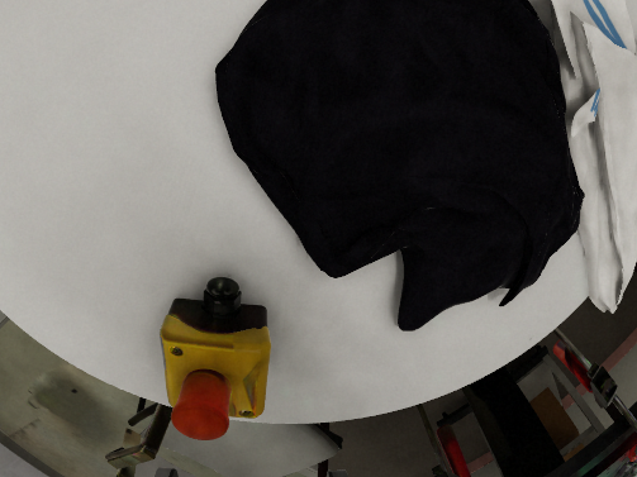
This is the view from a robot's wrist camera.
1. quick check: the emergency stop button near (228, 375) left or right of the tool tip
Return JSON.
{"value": "left"}
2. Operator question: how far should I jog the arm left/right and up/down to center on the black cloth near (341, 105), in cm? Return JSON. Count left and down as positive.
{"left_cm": -4.9, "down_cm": -15.1}
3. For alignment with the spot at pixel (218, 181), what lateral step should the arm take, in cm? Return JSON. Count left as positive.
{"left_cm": 2.8}
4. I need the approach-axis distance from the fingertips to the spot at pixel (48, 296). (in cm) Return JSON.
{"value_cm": 16.8}
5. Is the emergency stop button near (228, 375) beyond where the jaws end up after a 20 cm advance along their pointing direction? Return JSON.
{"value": false}
